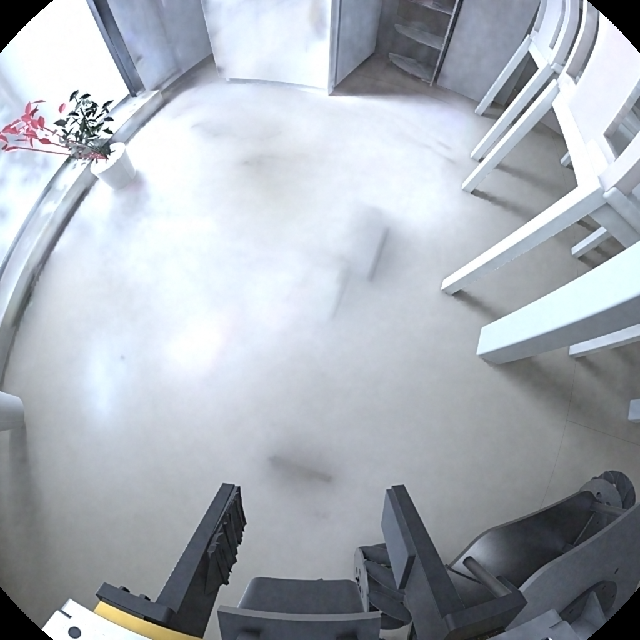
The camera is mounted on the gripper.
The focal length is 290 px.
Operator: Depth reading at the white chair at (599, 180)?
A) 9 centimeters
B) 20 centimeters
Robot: B)
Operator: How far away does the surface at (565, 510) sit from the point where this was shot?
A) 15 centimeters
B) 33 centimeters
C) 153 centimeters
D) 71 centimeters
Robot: B)
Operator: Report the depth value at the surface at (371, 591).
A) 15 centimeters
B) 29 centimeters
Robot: B)
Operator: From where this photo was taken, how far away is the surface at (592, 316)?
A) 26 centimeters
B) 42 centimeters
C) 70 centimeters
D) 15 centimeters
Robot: A)
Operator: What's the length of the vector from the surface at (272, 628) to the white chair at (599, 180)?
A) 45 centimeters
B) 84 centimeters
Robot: A)
